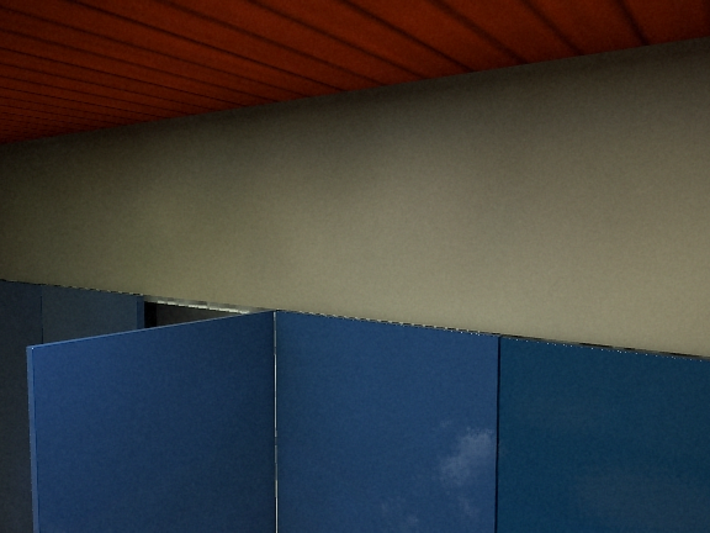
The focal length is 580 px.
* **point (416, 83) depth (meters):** 0.935
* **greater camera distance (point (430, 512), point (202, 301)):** point (202, 301)
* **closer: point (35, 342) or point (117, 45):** point (117, 45)
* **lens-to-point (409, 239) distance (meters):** 0.959
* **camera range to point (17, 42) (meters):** 0.767
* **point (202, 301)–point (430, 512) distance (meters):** 0.678
